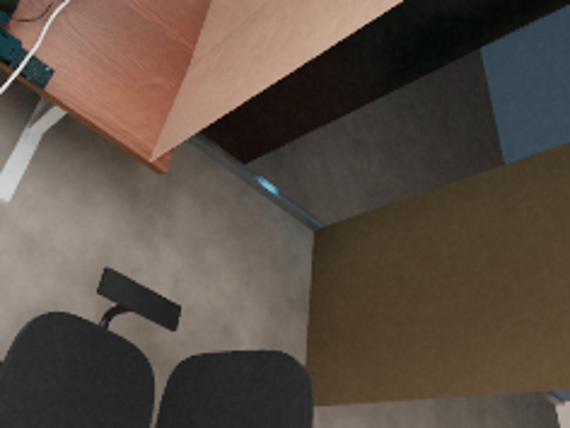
Need depth of the spot at (88, 112) from the camera. [m] Roughly is fine.
About 1.3 m.
How far does the camera sit from the spot at (95, 407), in m? Roughly is fine.
About 1.5 m.
Give me the depth of the spot at (146, 192). [m] Roughly is fine.
About 2.3 m.
The spot at (121, 330) and the spot at (90, 400): which one is nearer to the camera?
The spot at (90, 400).
